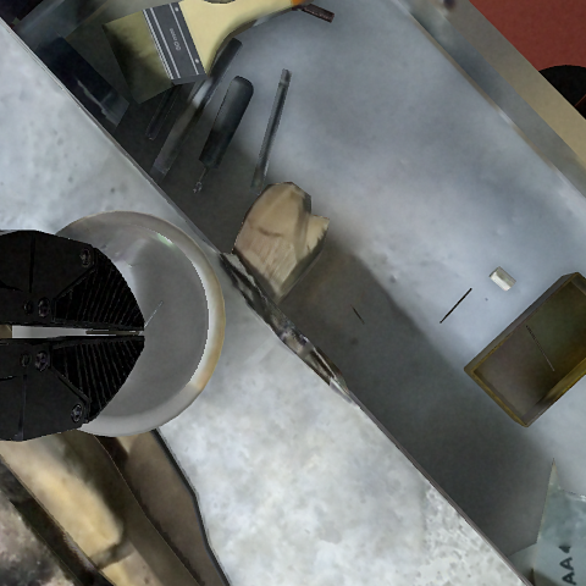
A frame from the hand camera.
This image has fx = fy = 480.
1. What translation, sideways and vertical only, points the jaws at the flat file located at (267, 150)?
Right 1.9 cm, then up 17.6 cm.
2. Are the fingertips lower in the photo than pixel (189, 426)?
No.
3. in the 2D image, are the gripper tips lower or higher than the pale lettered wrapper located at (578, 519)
Higher.
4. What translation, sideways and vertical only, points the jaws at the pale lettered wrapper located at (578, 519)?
Right 28.4 cm, then down 15.6 cm.
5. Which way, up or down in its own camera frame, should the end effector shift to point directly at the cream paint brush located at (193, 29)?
Up.
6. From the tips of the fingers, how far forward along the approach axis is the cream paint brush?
Roughly 23.2 cm.
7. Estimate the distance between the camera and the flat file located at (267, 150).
Roughly 46.4 cm.
